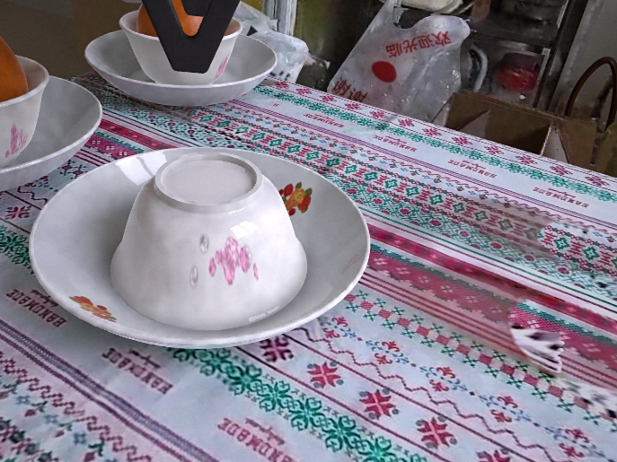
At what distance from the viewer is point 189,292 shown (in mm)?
269

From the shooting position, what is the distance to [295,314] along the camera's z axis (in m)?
0.275

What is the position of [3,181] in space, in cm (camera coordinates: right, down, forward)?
(-18.5, -3.0, 33.3)

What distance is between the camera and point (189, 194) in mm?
277

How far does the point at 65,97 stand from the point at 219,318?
0.878ft

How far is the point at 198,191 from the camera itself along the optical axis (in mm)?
279

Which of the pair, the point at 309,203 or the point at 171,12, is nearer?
the point at 171,12

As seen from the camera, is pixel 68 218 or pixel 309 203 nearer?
pixel 68 218

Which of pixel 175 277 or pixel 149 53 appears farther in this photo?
pixel 149 53

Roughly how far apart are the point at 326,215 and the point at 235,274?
89 mm

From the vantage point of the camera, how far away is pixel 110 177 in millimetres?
339

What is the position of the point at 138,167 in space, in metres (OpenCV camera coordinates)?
(-0.108, -0.041, 0.352)

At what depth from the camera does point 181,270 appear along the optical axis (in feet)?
0.873

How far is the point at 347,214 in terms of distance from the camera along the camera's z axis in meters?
0.329

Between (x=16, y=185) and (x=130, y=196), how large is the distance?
0.248 feet

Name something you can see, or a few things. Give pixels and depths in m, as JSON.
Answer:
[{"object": "white bowl", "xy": [222, 222], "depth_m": 0.266}, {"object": "white round plate", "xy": [92, 220], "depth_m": 0.320}]

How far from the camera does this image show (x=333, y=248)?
32.0 cm

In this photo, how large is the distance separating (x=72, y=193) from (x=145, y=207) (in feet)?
0.226
